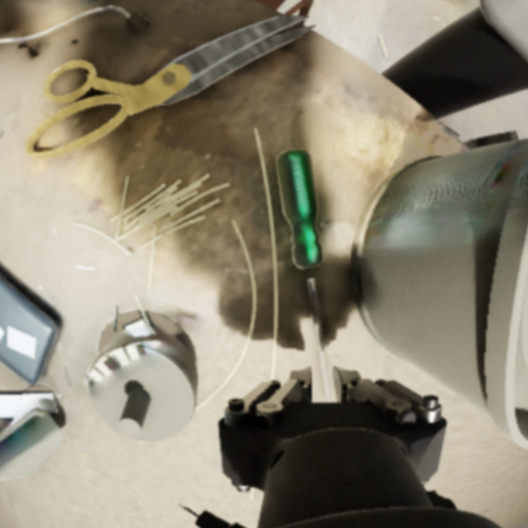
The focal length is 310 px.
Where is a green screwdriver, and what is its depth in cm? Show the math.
Location: (305, 208)
Edges: (292, 149), (309, 267)
Apparent size = √((309 - 292)² + (267 - 149)²) = 119 px
Actual size ≈ 8.5 cm
Depth = focal length · actual size / apparent size = 310 · 8.5 / 119 = 22.1 cm
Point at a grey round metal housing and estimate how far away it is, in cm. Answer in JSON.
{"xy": [469, 228], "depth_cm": 13.5}
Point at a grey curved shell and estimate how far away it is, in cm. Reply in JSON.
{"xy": [20, 462], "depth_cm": 15.6}
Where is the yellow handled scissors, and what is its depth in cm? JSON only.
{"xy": [150, 93], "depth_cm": 17.0}
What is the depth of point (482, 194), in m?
0.134
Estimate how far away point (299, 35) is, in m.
0.197
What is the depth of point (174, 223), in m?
0.206
